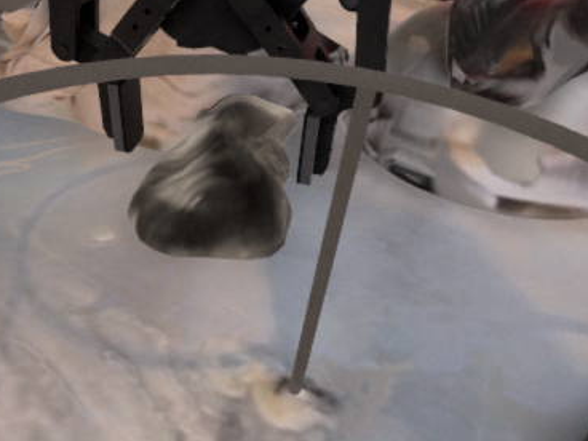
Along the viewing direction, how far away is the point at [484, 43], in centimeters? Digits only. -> 31
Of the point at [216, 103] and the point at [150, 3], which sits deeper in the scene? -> point at [216, 103]
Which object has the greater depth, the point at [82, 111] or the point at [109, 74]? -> point at [82, 111]
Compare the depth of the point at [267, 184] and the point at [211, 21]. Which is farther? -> point at [267, 184]
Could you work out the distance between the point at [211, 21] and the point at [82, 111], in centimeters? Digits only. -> 15
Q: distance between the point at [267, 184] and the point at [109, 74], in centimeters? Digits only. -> 16
